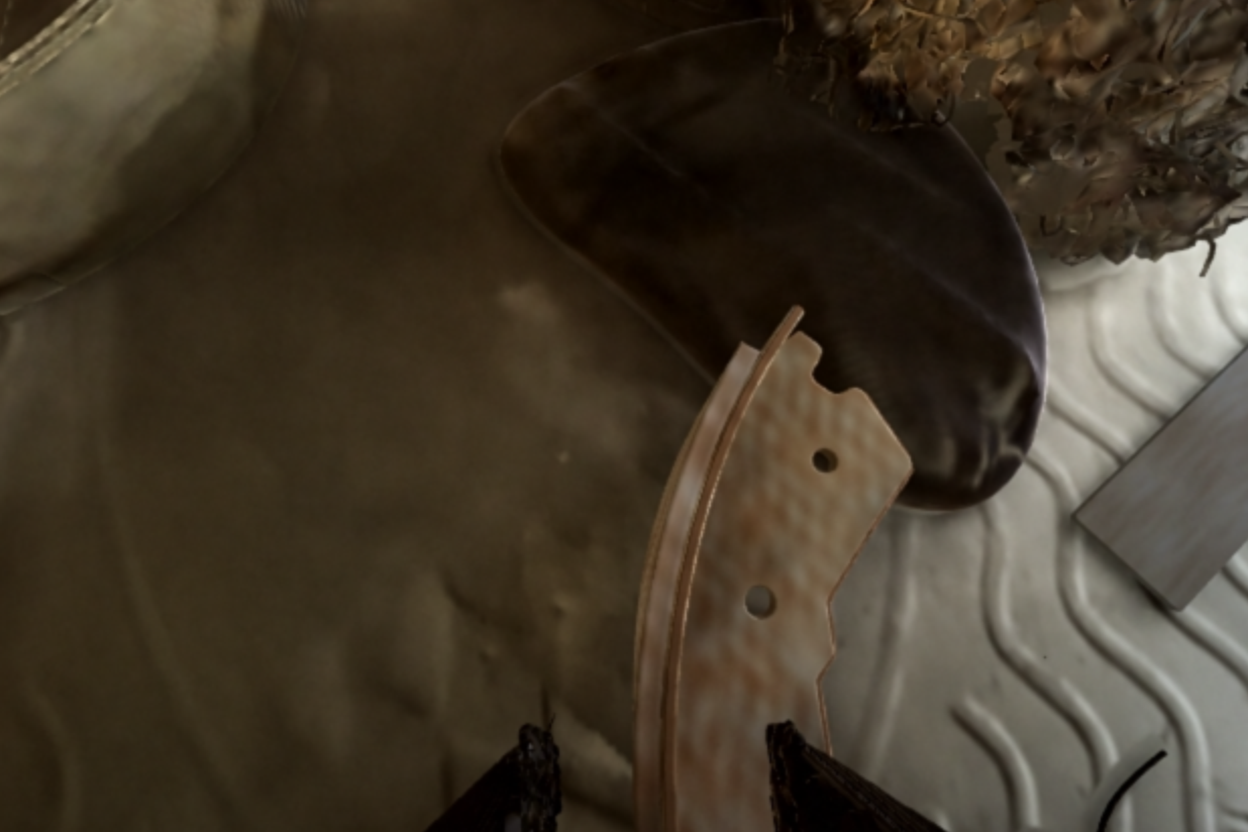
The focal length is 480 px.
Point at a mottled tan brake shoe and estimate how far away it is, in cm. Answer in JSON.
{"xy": [734, 515], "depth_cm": 8.6}
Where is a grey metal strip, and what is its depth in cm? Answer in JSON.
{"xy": [1206, 499], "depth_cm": 11.1}
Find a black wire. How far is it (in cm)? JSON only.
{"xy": [1115, 798], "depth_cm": 9.4}
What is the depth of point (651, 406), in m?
0.119
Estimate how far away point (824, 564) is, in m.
0.083
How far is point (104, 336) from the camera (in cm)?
12.4
